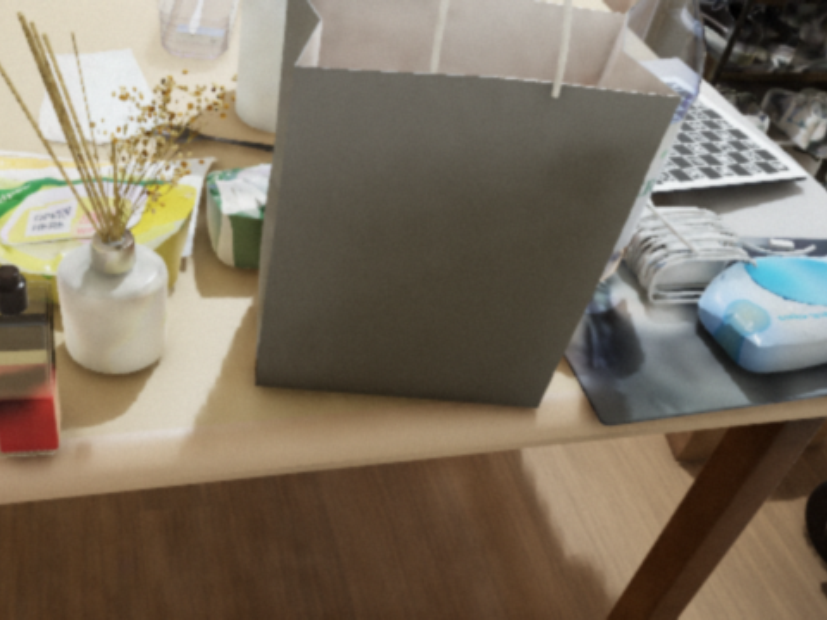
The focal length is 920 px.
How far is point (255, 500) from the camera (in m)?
1.51
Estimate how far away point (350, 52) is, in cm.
59.5
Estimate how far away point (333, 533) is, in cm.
147.9
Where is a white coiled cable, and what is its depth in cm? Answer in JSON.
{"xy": [686, 254], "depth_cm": 75.7}
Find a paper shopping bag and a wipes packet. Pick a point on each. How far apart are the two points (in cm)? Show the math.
Paper shopping bag: pixel (445, 235), depth ≈ 55.9 cm
Wipes packet: pixel (757, 334), depth ≈ 69.7 cm
Difference in the image plane ≈ 26.9 cm
Depth difference = 69.7 - 55.9 = 13.8 cm
Distance = √(difference in the image plane² + depth difference²) = √(26.9² + 13.8²) = 30.2 cm
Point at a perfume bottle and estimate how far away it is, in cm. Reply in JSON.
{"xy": [18, 421], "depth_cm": 57.1}
